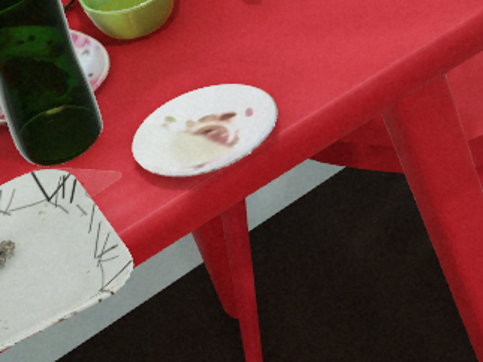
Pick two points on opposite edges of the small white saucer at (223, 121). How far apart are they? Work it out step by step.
True span ~ 12.7 cm
Edge pixels: (133, 154), (276, 106)
Span in the image = sqrt((276 - 133)**2 + (154 - 106)**2) = 151 px
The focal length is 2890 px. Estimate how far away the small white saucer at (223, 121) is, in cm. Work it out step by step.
Distance from the camera = focal length * true span / span in the image = 2890 * 12.7 / 151 = 243.1 cm
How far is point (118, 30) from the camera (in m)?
2.592
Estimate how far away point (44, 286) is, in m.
2.332
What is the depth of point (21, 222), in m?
2.408
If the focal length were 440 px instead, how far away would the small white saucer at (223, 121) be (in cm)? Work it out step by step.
Distance from the camera = focal length * true span / span in the image = 440 * 12.7 / 151 = 37.0 cm
